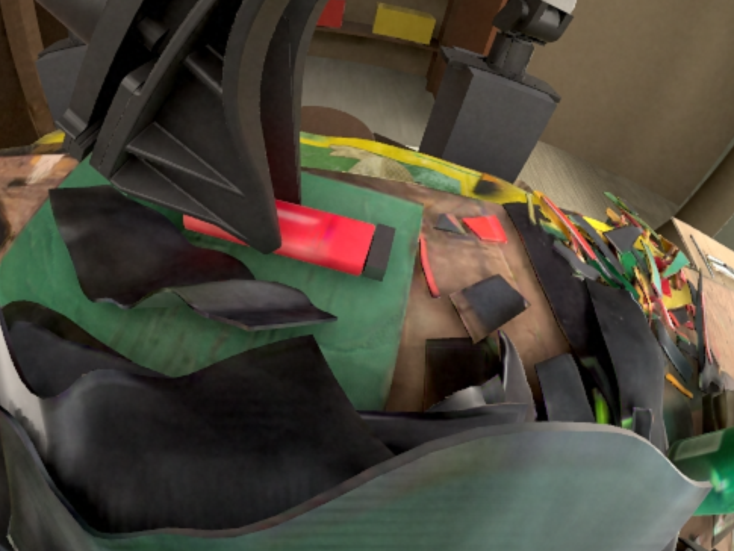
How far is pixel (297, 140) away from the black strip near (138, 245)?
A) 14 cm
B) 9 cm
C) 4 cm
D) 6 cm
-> B) 9 cm
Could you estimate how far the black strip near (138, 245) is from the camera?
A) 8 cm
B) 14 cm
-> B) 14 cm
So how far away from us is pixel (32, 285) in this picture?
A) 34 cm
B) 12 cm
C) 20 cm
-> B) 12 cm
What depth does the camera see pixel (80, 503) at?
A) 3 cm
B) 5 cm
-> B) 5 cm
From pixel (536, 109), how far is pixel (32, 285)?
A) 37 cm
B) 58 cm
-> B) 58 cm
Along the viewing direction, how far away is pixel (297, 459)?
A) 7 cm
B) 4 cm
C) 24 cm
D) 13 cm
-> A) 7 cm
